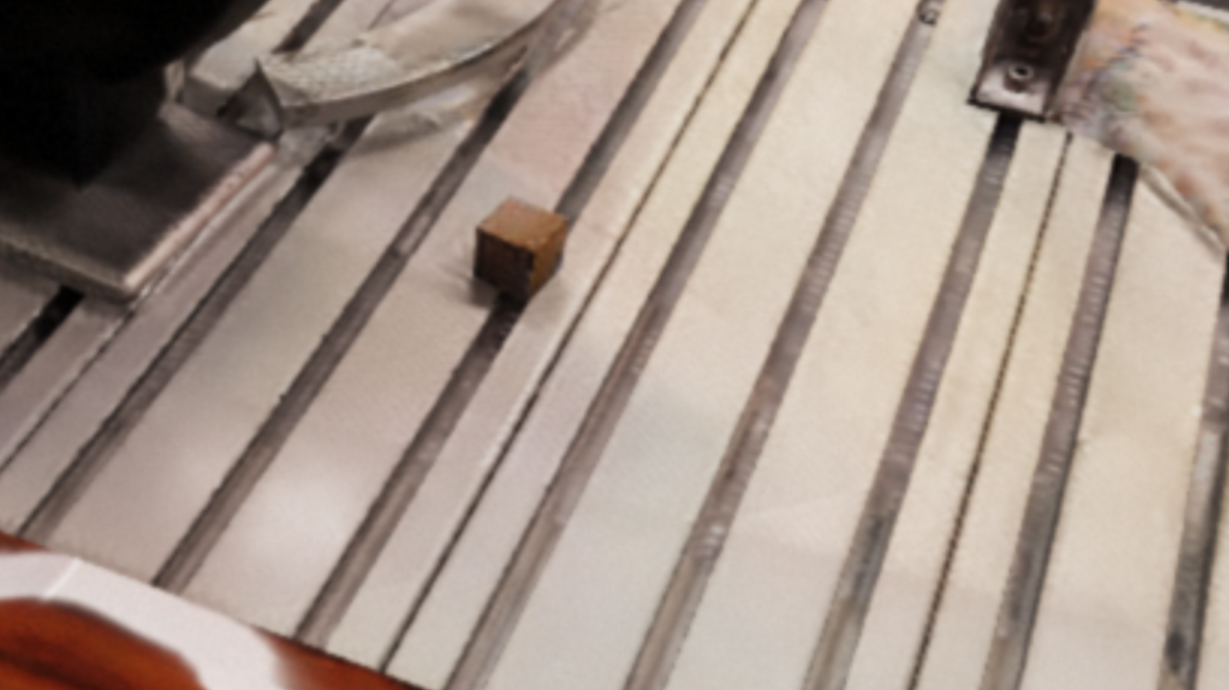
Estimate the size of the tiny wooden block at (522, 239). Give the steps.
Actual size: about 2.7 cm
Edges: (501, 288), (538, 205)
Size in the image = sqrt((538 - 501)^2 + (288 - 205)^2) = 91 px
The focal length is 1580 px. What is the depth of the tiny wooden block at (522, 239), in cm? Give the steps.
Depth = focal length * actual size / size in the image = 1580 * 2.7 / 91 = 46.9 cm
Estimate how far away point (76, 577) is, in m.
0.40
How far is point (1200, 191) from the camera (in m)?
0.51
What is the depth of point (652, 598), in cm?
40.2
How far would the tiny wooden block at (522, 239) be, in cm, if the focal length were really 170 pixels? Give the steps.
Depth = focal length * actual size / size in the image = 170 * 2.7 / 91 = 5.0 cm
